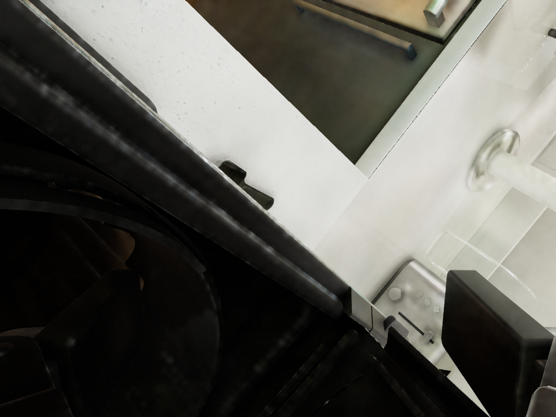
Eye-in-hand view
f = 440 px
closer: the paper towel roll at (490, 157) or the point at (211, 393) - the point at (211, 393)
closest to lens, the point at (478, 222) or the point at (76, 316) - the point at (76, 316)
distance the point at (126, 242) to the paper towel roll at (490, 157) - 1008 mm
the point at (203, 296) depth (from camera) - 123 mm
